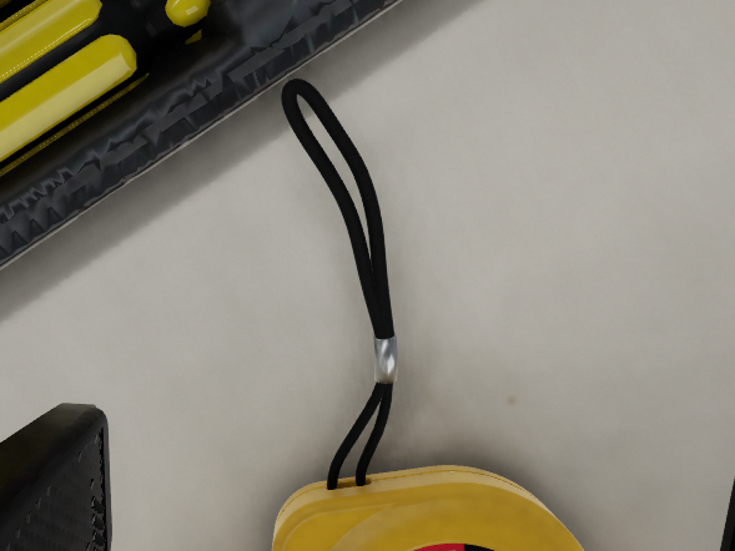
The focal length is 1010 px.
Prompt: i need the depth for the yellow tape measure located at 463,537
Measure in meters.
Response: 0.172 m

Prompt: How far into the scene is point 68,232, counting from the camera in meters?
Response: 0.190 m

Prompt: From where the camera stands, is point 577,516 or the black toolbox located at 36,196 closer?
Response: the black toolbox located at 36,196

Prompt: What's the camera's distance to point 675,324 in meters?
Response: 0.196 m

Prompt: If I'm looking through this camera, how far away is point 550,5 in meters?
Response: 0.194 m

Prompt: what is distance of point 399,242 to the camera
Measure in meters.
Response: 0.193 m

